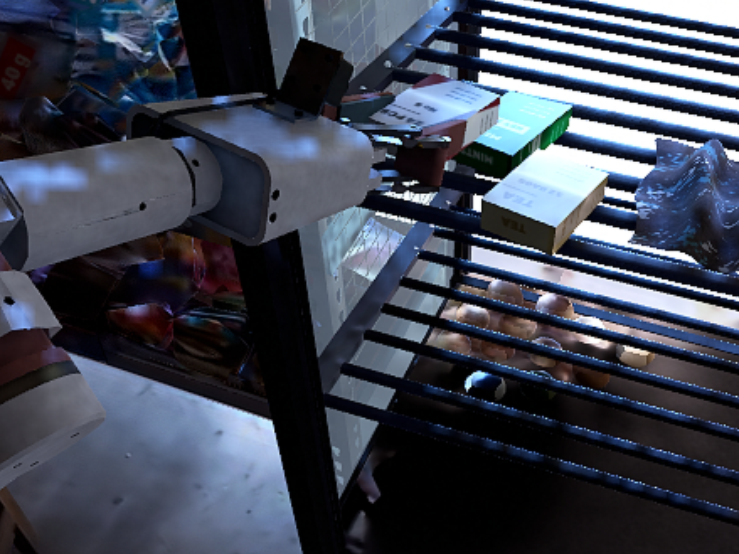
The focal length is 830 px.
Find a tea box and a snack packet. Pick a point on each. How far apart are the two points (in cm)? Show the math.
Tea box: at (552, 214), depth ≈ 53.6 cm
Snack packet: at (154, 282), depth ≈ 117.4 cm
Difference across the image ≈ 51.3 cm
Depth difference = 117.4 - 53.6 = 63.8 cm
Straight-line distance = √(difference across the image² + depth difference²) = √(51.3² + 63.8²) = 81.9 cm
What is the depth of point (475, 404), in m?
0.778
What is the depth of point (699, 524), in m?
0.980
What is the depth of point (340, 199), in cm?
41.3
